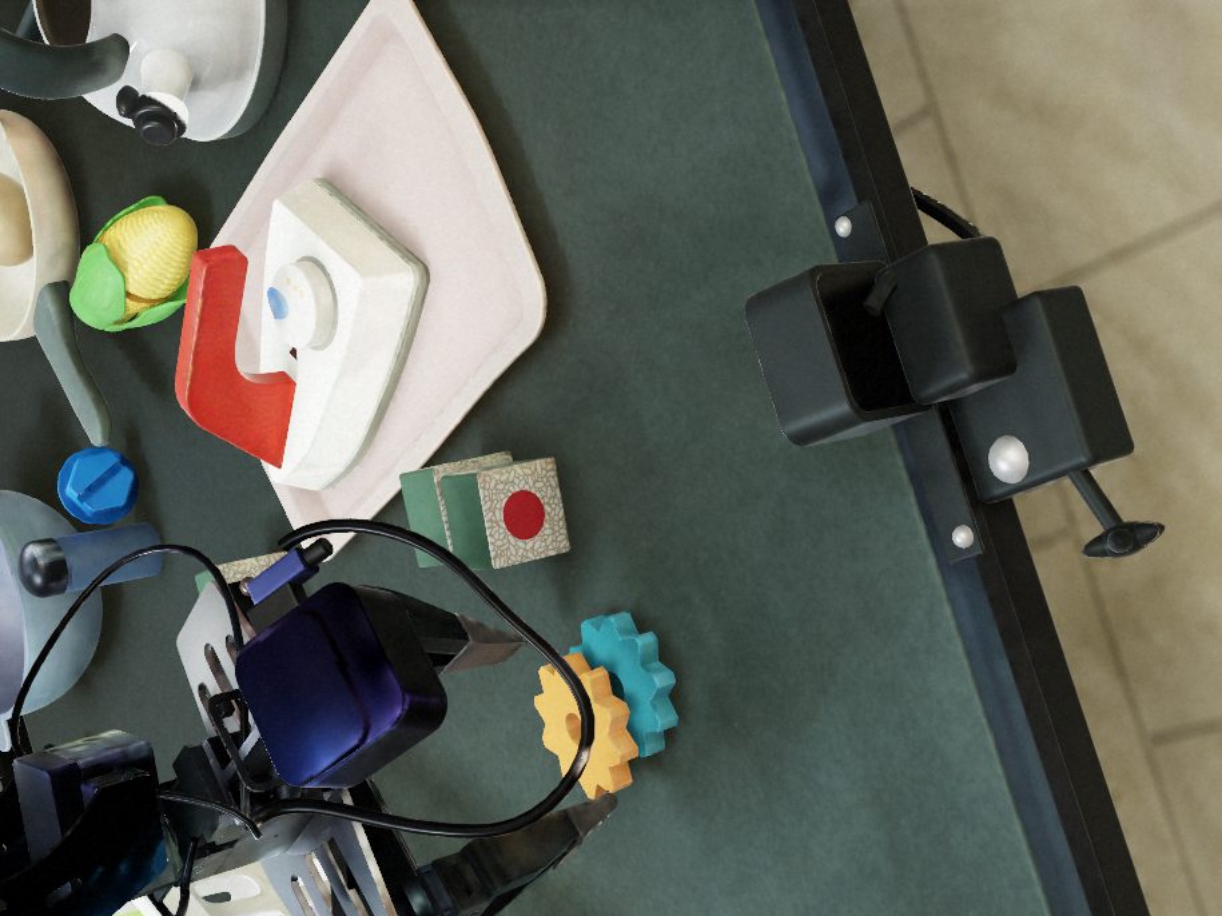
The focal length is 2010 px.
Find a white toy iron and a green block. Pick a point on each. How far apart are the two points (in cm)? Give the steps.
White toy iron: at (353, 282), depth ≈ 76.2 cm
Green block: at (485, 516), depth ≈ 71.4 cm
Gap in the image plane ≈ 10.4 cm
Depth gap = 76.2 - 71.4 = 4.8 cm
Total distance = sqrt(gap in the image plane^2 + depth gap^2) = sqrt(10.4^2 + 4.8^2) = 11.5 cm
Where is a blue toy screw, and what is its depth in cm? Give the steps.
Position in the image: (88, 480)
Edge pixels: (57, 486), (138, 486)
Span in pixels = 138 - 57 = 81 px
Actual span ≈ 3.8 cm
Distance from the camera = focal length * actual span / span in pixels = 2010 * 3.8 / 81 = 94.3 cm
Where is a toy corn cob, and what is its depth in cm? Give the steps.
Position in the image: (154, 271)
Edge pixels: (117, 330), (159, 196)
Span in pixels = sqrt((159 - 117)^2 + (330 - 196)^2) = 140 px
Actual span ≈ 6.5 cm
Distance from the camera = focal length * actual span / span in pixels = 2010 * 6.5 / 140 = 93.3 cm
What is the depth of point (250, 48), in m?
0.81
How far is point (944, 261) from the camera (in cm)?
56.8
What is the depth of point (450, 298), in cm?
76.1
